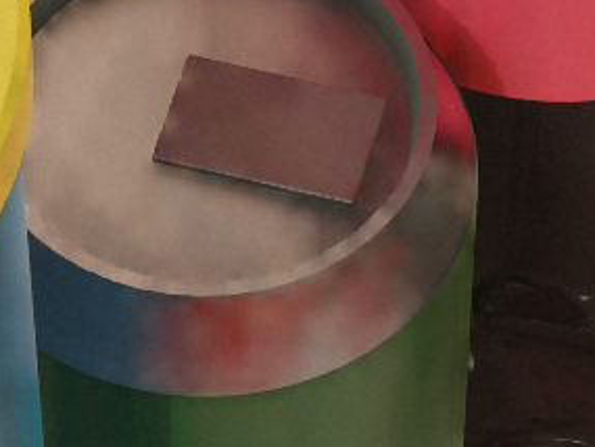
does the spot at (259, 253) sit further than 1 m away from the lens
no
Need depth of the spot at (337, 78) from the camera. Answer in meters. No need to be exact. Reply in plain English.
Seen from the camera, the spot at (337, 78) lies at a depth of 0.53 m.
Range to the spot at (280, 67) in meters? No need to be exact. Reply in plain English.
From the viewpoint of this photo, the spot at (280, 67) is 0.53 m away.
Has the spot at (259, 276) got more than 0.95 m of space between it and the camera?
no
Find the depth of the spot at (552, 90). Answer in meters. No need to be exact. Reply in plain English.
The image puts the spot at (552, 90) at a depth of 0.55 m.
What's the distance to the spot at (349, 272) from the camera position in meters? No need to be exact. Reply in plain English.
The spot at (349, 272) is at a depth of 0.52 m.
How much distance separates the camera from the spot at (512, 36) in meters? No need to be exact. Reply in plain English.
The distance between the camera and the spot at (512, 36) comes out to 0.54 m.
